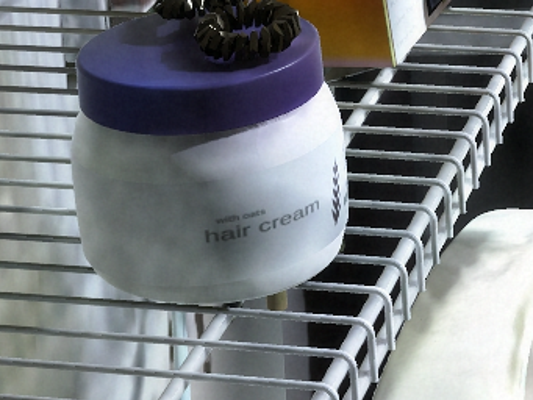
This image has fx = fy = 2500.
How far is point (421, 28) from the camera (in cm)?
112.0
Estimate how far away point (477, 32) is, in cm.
116.4
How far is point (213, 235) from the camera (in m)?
0.886
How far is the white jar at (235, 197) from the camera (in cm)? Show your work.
Real span ~ 9.9 cm
Edge pixels: (76, 216), (346, 185)
Apparent span = sqrt((346 - 76)**2 + (216 - 185)**2) = 272 px
Depth = focal length * real span / apparent span = 2500 * 9.9 / 272 = 91.0 cm
